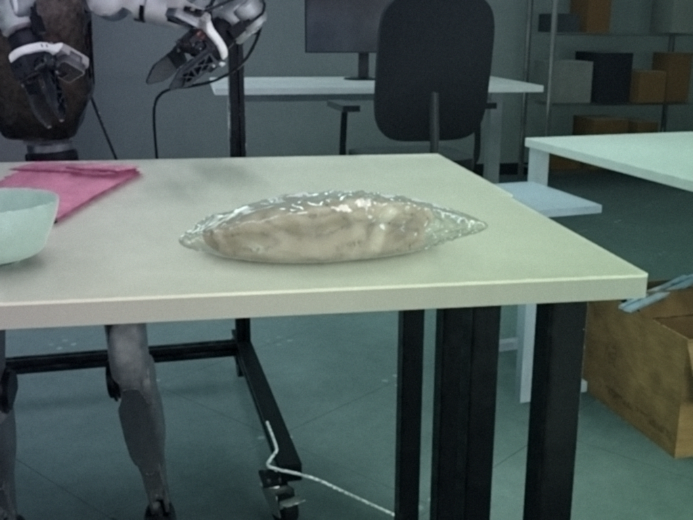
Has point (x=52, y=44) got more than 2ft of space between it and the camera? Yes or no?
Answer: Yes
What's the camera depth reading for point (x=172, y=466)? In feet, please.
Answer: 6.8
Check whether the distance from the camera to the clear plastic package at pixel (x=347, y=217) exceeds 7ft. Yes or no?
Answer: No
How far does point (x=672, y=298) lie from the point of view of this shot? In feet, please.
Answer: 7.6
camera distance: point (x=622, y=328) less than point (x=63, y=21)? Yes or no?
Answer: No
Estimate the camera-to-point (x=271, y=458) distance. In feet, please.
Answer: 6.0
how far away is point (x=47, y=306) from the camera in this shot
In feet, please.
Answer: 2.5
